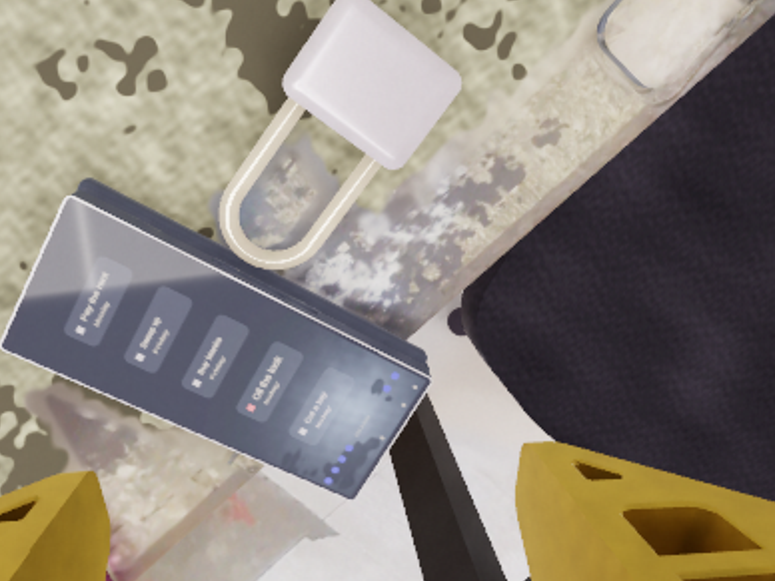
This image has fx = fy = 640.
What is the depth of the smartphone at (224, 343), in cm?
26.8
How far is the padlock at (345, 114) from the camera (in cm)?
25.0
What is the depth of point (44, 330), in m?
0.26
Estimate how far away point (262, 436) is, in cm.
28.3
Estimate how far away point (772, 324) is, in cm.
79.4
